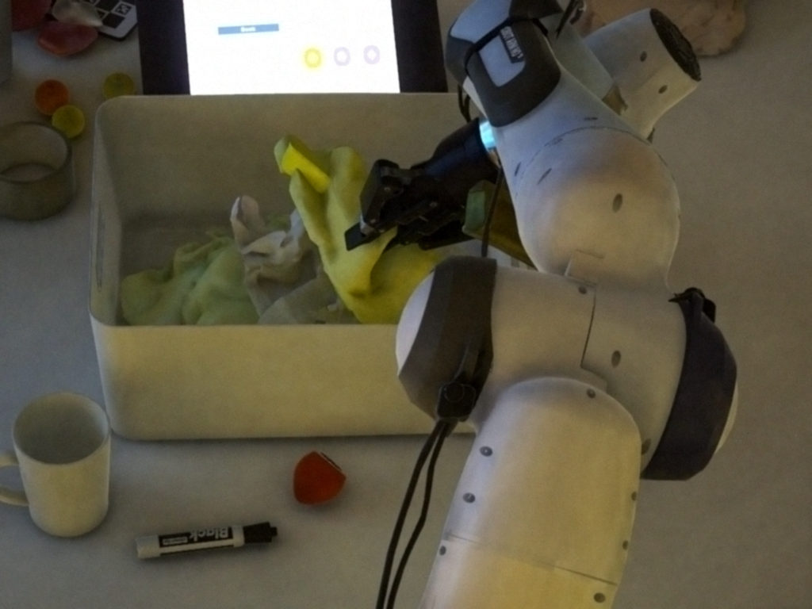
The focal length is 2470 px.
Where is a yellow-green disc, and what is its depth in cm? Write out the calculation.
Pixel: (74, 120)
Opposite edges: (56, 110), (81, 129)
Apparent size = √((81 - 56)² + (129 - 110)²) = 31 px
Real size ≈ 3.2 cm
Distance from the camera = focal length · real size / apparent size = 2470 · 3.2 / 31 = 255.0 cm
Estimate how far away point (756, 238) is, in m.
2.41
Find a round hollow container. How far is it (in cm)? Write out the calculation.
Pixel: (15, 151)
Opposite edges: (37, 121), (37, 220)
Apparent size = 220 - 121 = 99 px
Real size ≈ 10.0 cm
Distance from the camera = focal length · real size / apparent size = 2470 · 10.0 / 99 = 249.5 cm
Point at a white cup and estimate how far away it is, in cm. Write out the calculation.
Pixel: (58, 446)
Opposite edges: (52, 534), (57, 391)
Apparent size = √((57 - 52)² + (534 - 391)²) = 143 px
Real size ≈ 12.5 cm
Distance from the camera = focal length · real size / apparent size = 2470 · 12.5 / 143 = 215.9 cm
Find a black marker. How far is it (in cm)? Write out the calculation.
Pixel: (208, 539)
Opposite edges: (137, 548), (243, 535)
Apparent size = √((243 - 137)² + (548 - 535)²) = 107 px
Real size ≈ 9.1 cm
Distance from the camera = focal length · real size / apparent size = 2470 · 9.1 / 107 = 210.1 cm
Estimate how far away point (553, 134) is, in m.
1.68
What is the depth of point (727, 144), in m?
2.50
